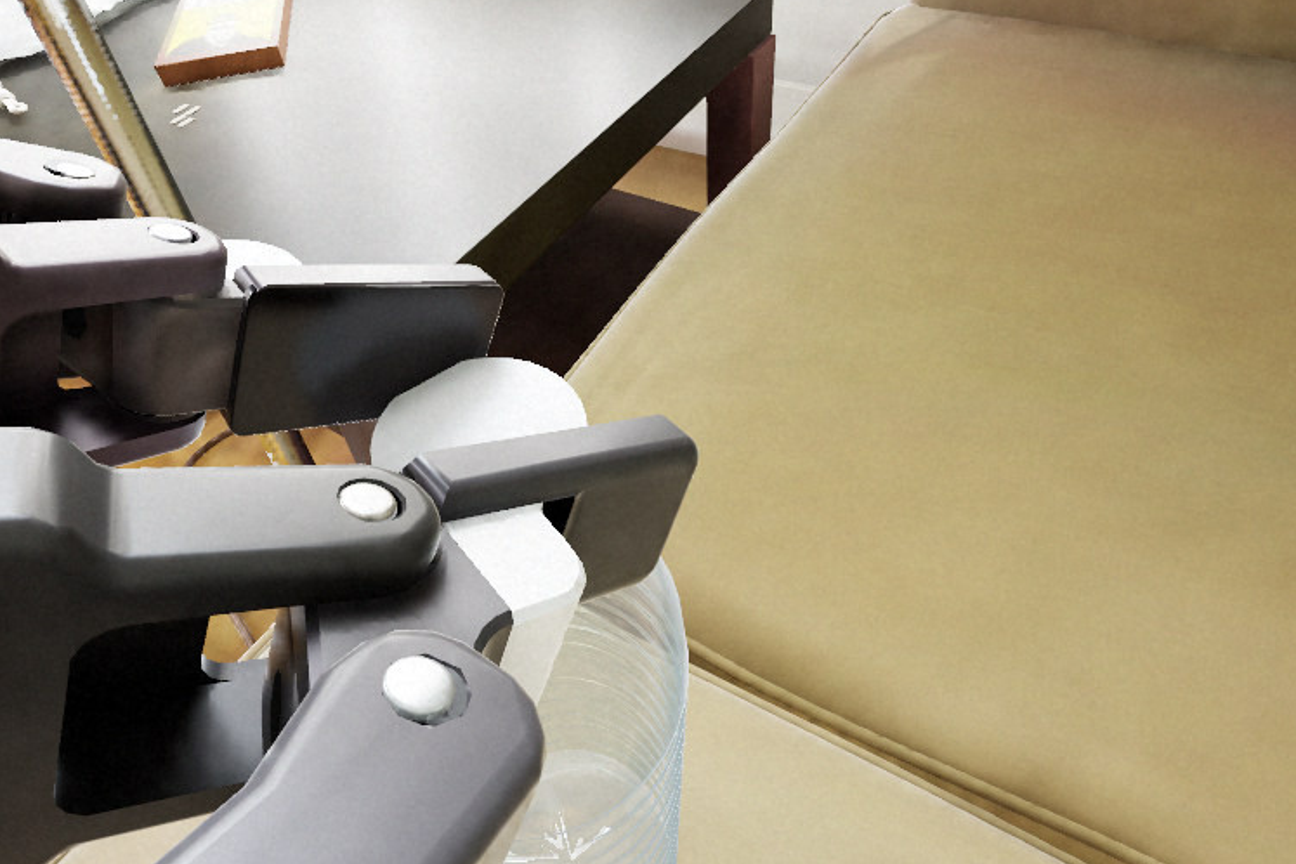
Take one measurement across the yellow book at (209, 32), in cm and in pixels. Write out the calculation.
Physical span ≈ 11.3 cm
Edges: (165, 40), (291, 19)
Span in the image = √((291 − 165)² + (40 − 19)²) = 128 px
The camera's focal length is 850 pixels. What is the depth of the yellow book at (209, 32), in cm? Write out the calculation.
Distance = focal length × physical span ÷ span in the image = 850 × 11.3 ÷ 128 = 75.0 cm
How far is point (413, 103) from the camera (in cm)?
67.2
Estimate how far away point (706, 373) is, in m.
0.43
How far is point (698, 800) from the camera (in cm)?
25.9
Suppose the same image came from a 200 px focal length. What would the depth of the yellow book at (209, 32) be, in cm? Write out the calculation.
Distance = focal length × physical span ÷ span in the image = 200 × 11.3 ÷ 128 = 17.7 cm
